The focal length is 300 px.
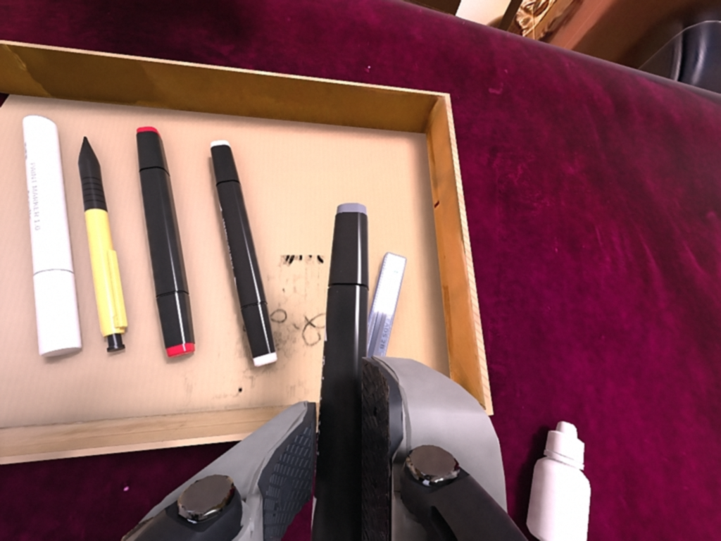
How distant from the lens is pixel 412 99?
21.0 centimetres

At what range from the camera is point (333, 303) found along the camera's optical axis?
3.94 inches

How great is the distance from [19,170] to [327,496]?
0.843 ft

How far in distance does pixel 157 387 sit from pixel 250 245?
0.092 meters

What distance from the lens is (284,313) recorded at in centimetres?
18.2

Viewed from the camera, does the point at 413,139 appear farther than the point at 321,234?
Yes

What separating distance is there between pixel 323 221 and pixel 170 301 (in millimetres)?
103

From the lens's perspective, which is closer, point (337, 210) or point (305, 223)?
point (337, 210)

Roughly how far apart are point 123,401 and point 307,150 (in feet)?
0.626

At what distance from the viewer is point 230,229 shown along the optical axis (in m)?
0.177

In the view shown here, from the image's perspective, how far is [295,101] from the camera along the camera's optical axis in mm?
209

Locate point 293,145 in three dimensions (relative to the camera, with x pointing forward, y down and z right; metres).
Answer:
(0.219, -0.093, -0.049)

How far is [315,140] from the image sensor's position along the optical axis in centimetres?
22.3

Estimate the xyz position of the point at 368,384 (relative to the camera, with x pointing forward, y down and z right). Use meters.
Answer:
(0.073, 0.028, 0.002)

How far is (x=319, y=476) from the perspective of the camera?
0.085 meters

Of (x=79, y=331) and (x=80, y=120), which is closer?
(x=79, y=331)

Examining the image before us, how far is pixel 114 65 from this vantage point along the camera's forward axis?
0.180 meters

